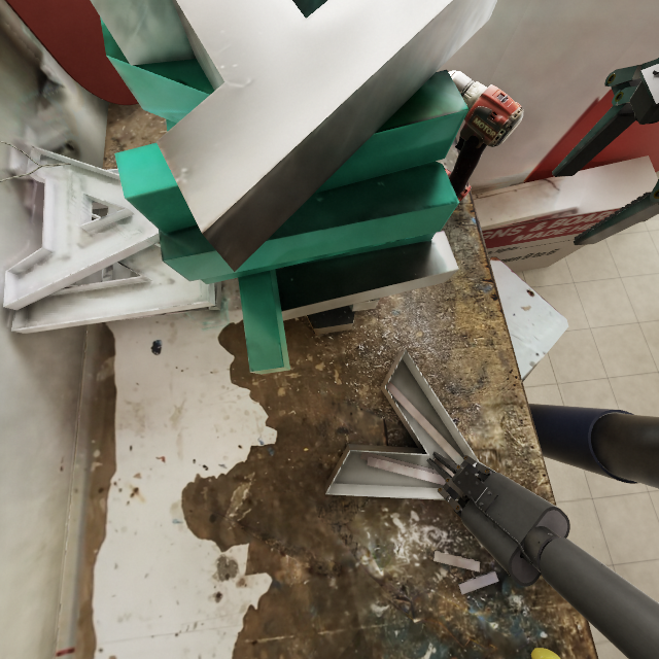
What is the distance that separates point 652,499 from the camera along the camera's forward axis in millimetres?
1329

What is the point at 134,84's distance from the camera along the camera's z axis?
27.3cm

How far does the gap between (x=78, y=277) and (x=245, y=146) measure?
448 millimetres

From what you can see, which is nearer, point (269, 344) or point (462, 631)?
point (269, 344)

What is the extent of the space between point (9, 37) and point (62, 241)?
0.42 m

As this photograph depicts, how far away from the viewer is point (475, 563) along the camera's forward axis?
0.45m

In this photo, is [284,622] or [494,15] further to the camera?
[494,15]

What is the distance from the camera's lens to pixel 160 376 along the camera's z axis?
21.25 inches

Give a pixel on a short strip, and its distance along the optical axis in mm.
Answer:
[478, 581], 448 mm

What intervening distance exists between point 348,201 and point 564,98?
1.07 meters

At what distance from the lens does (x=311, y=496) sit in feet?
1.59

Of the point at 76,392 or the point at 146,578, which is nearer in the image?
the point at 146,578

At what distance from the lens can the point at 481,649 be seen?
0.43 meters

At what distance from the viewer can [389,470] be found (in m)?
0.48

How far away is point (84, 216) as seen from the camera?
1.465 feet

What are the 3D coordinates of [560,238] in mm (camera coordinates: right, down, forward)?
(1103, -435, 1236)

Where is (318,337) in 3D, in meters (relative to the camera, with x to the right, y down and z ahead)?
(-0.023, 0.016, 0.553)

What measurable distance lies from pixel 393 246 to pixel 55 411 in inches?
26.95
